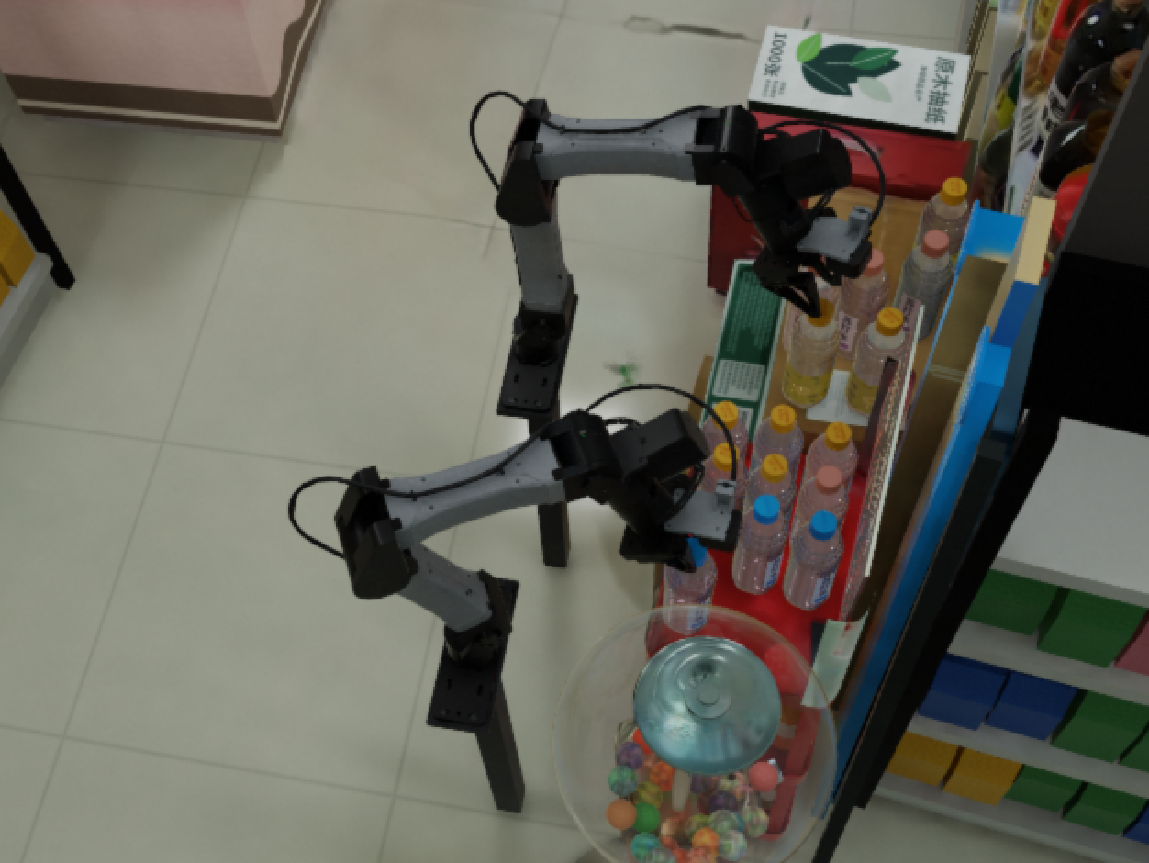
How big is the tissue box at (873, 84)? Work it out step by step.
Actual size ≈ 30.0 cm
Edges: (756, 67), (963, 98)
Size in pixels = sqrt((963 - 756)^2 + (98 - 67)^2) = 209 px
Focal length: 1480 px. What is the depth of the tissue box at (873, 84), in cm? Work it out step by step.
Depth = focal length * actual size / size in pixels = 1480 * 30.0 / 209 = 212.4 cm
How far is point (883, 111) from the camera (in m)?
2.144
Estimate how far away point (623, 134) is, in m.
1.661
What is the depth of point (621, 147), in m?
1.658
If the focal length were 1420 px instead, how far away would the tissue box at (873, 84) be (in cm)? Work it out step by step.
Depth = focal length * actual size / size in pixels = 1420 * 30.0 / 209 = 203.8 cm
